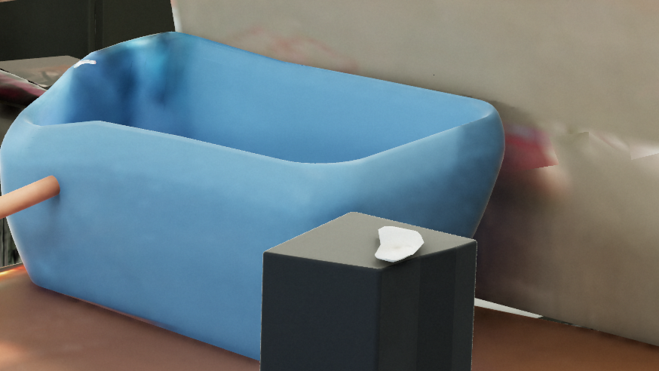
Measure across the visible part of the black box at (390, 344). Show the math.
True span ≈ 14.8 cm
Edge pixels: (260, 338), (471, 348)
Span in the image = √((471 - 260)² + (348 - 338)²) = 211 px
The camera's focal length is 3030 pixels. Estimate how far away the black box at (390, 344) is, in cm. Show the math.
Distance = focal length × true span / span in the image = 3030 × 14.8 / 211 = 212.5 cm
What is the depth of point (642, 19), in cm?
216.6
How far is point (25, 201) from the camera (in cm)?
228.0
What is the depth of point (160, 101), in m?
2.511
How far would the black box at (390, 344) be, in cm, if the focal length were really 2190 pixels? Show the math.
Distance = focal length × true span / span in the image = 2190 × 14.8 / 211 = 153.6 cm
